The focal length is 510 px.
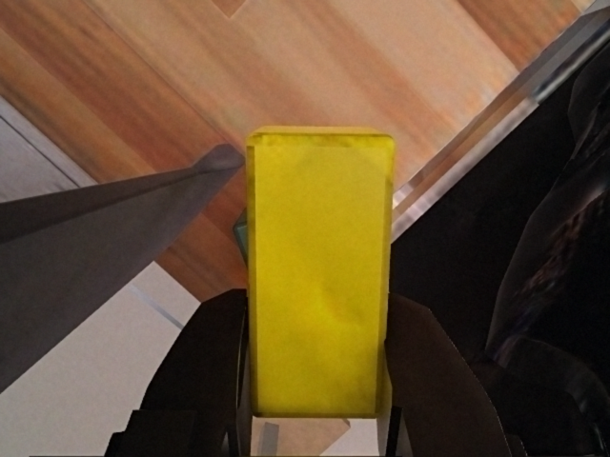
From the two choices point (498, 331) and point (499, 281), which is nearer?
point (498, 331)

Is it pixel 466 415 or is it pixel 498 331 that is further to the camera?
pixel 498 331

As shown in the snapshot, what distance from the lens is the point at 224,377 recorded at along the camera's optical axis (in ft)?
0.305

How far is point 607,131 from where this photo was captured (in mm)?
340

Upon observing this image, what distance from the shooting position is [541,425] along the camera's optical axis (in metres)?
0.273

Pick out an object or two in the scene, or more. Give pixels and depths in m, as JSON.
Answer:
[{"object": "yellow block", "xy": [332, 246], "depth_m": 0.099}]

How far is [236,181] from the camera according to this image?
194 mm

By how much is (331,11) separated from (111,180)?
0.102m

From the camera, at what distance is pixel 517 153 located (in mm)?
526

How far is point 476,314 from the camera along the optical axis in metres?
0.400

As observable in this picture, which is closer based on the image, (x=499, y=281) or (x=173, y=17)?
(x=173, y=17)

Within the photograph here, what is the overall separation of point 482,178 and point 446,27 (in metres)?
0.410

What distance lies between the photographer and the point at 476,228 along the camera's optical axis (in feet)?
1.635

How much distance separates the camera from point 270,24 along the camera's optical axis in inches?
7.15

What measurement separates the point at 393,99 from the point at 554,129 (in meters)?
0.363

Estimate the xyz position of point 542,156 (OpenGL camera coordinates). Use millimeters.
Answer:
(219, 66, -471)

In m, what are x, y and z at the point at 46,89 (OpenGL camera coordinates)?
(-0.094, 0.051, -0.186)

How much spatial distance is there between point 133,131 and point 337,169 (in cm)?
12.0
